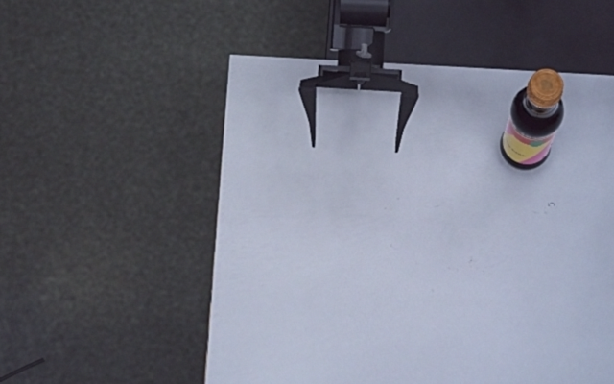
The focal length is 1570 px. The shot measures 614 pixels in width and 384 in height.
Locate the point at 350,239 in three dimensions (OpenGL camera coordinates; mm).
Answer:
(56, -61, -2030)

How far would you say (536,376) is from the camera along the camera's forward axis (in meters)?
1.972

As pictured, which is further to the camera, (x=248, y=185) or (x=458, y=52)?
(x=458, y=52)

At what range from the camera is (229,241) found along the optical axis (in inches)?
79.98

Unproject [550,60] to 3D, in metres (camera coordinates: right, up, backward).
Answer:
(0.396, 0.215, -2.556)

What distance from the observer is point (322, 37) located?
283.5 centimetres

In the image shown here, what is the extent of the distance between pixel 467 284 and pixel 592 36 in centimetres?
72.0

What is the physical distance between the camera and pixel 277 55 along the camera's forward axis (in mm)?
2826

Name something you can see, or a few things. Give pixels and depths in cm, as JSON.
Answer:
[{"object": "dark bottle", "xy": [520, 138], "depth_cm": 194.5}]

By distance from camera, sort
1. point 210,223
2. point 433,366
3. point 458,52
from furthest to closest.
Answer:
point 210,223, point 458,52, point 433,366

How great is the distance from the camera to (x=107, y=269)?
2.711m

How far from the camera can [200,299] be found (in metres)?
2.693

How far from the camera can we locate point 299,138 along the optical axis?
6.799 ft

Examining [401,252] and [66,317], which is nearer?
[401,252]

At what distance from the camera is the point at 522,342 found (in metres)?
1.986

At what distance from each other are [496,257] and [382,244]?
148mm

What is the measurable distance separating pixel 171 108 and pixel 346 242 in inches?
33.52

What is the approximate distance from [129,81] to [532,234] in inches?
40.45
